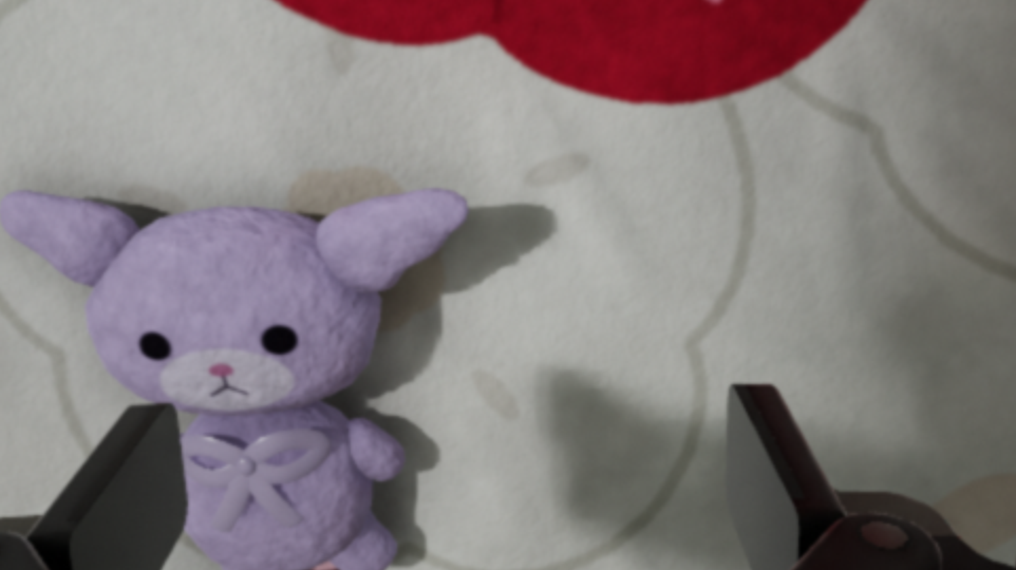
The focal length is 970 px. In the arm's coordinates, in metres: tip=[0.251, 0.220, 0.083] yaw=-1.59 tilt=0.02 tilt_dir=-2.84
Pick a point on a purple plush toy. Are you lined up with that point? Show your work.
Purple plush toy: pixel (262, 347)
Where the gripper would land: (472, 236)
Error right in the image ≈ -0.048 m
Error up in the image ≈ -0.012 m
Image right, in the arm's axes = (cos(yaw), sin(yaw)) = (cos(-1.59), sin(-1.59)) = (-0.019, -1.000)
Image up, in the arm's axes = (-sin(yaw), cos(yaw)) = (1.000, -0.019)
Move = error right · image right + error up · image up = -0.048 · (-0.019, -1.000) + (-0.012) · (1.000, -0.019) = (-0.011, 0.048) m
New position = tip + move = (0.251, 0.220) + (-0.011, 0.048) = (0.240, 0.268) m
Distance to move = √((-0.011)² + 0.048²) = 0.049 m
Lined up (within 0.02 m)? 0.049 ≥ 0.02, so no
